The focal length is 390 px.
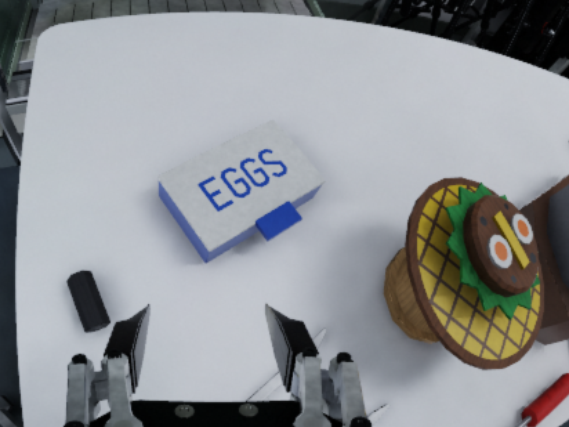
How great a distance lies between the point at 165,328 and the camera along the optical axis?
289mm

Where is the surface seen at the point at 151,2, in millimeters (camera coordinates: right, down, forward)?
(-384, -690, 1085)

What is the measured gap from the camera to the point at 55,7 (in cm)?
99.1

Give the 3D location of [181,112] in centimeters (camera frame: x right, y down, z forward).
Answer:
(-10.2, -10.5, 38.5)

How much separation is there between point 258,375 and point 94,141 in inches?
10.39

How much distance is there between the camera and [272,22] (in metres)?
0.494

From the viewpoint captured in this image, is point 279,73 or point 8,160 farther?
point 8,160

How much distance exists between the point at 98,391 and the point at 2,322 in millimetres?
999

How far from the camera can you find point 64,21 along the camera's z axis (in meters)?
0.968

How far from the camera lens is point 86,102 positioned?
36.2cm

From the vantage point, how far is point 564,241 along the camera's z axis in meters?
0.345

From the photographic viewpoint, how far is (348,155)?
419mm

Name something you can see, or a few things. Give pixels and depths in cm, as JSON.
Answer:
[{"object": "black hexagonal cylinder", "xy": [94, 311], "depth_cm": 26.0}, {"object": "box", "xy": [243, 169], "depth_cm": 33.2}, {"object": "round brown food", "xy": [493, 267], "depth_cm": 24.7}]

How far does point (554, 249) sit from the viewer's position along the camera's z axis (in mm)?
357

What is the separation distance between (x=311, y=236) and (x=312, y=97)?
17.6cm

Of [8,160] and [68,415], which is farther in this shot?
[8,160]

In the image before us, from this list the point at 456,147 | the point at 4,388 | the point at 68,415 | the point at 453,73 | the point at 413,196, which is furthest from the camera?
the point at 4,388

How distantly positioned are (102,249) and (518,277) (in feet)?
1.078
